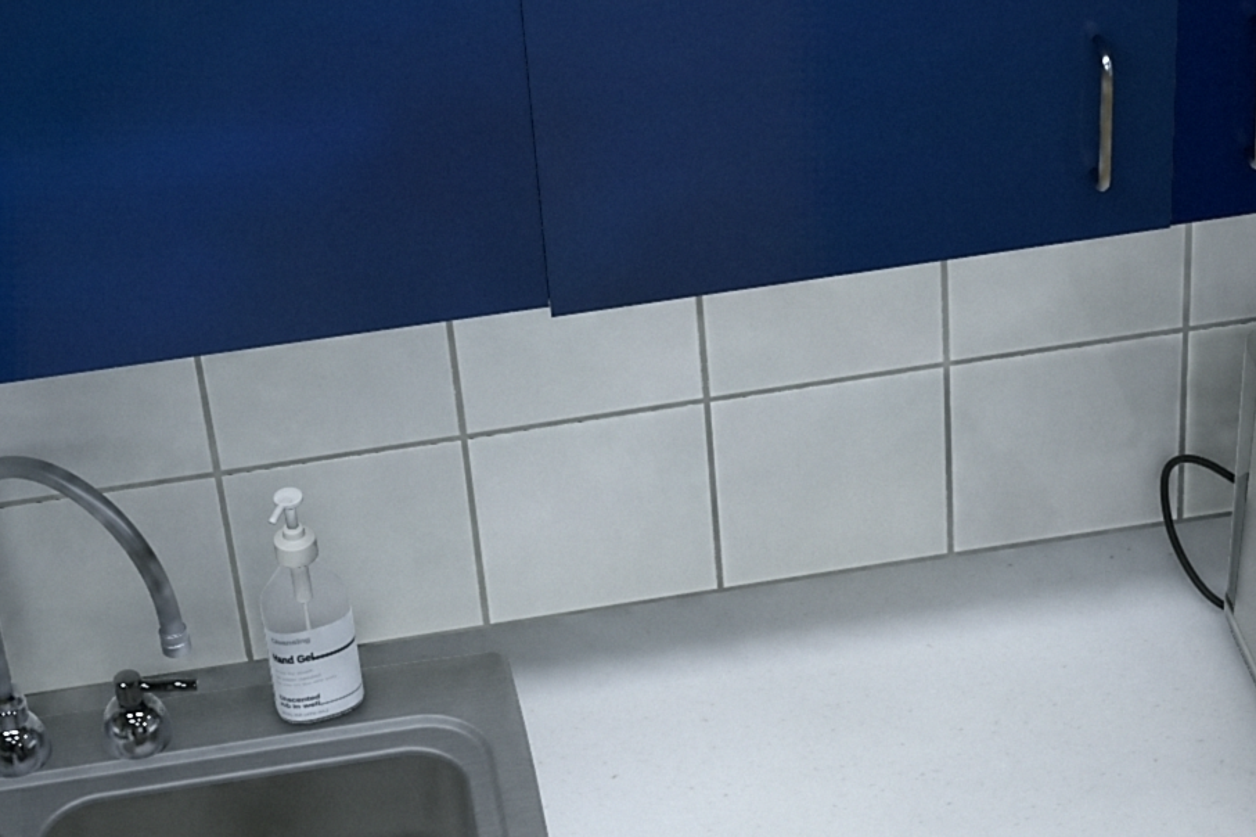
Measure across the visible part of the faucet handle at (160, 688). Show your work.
True size ~ 6.8 cm
Endpoints: (113, 688), (197, 688)
Size in the image = 197 - 113 = 84 px
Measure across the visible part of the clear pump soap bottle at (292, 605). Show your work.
True size ~ 7.2 cm
Endpoints: (260, 611), (348, 596)
Size in the image = sqrt((348 - 260)**2 + (611 - 596)**2) = 89 px
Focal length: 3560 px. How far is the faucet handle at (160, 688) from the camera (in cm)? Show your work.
Distance = focal length * true size / size in the image = 3560 * 6.8 / 84 = 288.2 cm
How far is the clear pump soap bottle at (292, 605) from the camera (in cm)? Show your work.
Distance = focal length * true size / size in the image = 3560 * 7.2 / 89 = 288.0 cm
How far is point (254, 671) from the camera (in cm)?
301.3
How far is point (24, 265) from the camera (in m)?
2.319
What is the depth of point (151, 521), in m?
2.917
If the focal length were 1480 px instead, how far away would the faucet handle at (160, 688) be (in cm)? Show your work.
Distance = focal length * true size / size in the image = 1480 * 6.8 / 84 = 119.8 cm
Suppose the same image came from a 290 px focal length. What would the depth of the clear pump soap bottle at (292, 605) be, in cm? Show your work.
Distance = focal length * true size / size in the image = 290 * 7.2 / 89 = 23.5 cm
